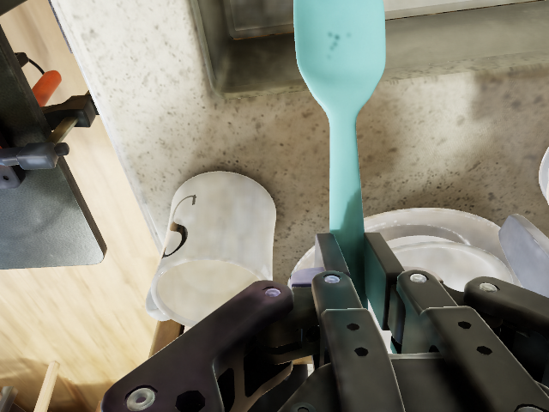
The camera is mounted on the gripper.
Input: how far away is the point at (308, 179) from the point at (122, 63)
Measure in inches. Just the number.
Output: 7.0
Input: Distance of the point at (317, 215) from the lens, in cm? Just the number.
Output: 40.3
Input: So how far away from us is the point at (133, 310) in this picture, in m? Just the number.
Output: 1.901
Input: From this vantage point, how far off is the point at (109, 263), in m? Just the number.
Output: 1.698
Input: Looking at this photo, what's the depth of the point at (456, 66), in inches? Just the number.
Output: 12.9
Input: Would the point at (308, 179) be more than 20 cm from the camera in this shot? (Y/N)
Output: Y.
